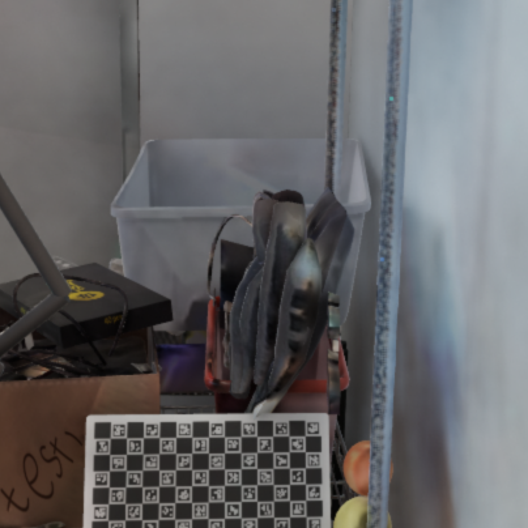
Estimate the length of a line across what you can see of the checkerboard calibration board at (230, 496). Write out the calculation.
Real size ≈ 30.0 cm
Edge pixels: (83, 498), (330, 495)
Size in the image = √((330 − 83)² + (498 − 495)²) = 247 px
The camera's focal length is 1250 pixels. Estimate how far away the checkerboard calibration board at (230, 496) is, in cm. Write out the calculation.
Depth = focal length × real size / size in the image = 1250 × 30.0 / 247 = 151.8 cm
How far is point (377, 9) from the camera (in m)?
2.146
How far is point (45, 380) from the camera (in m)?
1.549
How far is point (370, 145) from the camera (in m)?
2.227
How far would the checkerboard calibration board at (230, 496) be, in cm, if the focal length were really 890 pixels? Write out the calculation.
Depth = focal length × real size / size in the image = 890 × 30.0 / 247 = 108.1 cm
